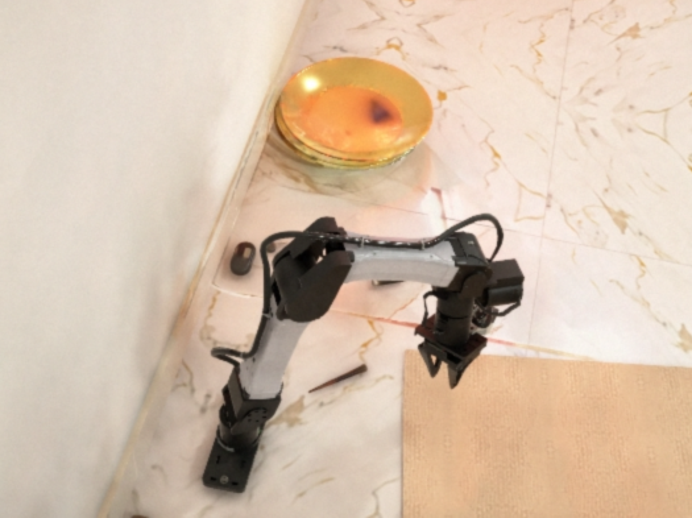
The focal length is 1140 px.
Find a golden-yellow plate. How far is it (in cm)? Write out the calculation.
Pixel: (323, 115)
Opposite edges: (279, 109), (432, 109)
Size in pixels = 432 - 279 = 153 px
True size ~ 31.2 cm
Distance = focal length * true size / size in pixels = 1140 * 31.2 / 153 = 232.5 cm
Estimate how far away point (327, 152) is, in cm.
224.4
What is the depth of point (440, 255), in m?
1.63
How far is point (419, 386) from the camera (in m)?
1.96
